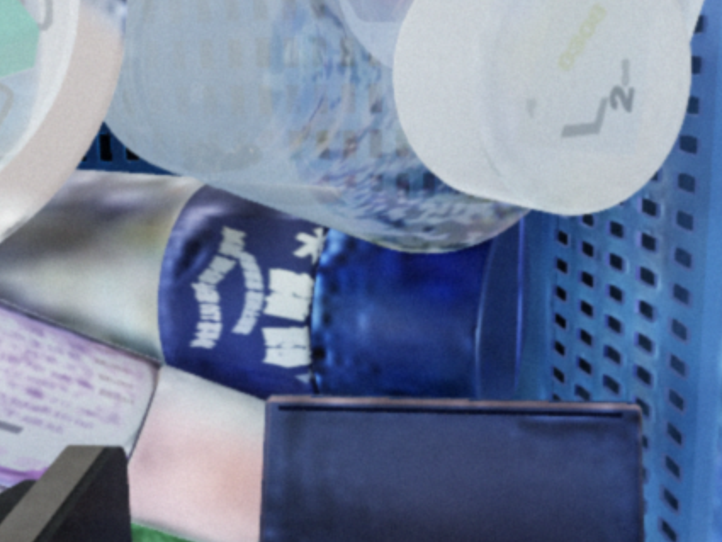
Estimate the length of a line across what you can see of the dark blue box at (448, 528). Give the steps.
True size ≈ 5.3 cm
Opposite edges: (260, 527), (643, 531)
Size in the image = √((643 − 260)² + (531 − 527)²) = 383 px
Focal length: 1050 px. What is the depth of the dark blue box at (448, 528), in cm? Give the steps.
Distance from the camera = focal length × true size ÷ size in the image = 1050 × 5.3 ÷ 383 = 14.5 cm
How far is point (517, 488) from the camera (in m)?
0.15
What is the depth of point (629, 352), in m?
0.24
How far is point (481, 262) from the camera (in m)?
0.20
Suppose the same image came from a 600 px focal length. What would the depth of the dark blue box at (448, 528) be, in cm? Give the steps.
Distance from the camera = focal length × true size ÷ size in the image = 600 × 5.3 ÷ 383 = 8.3 cm
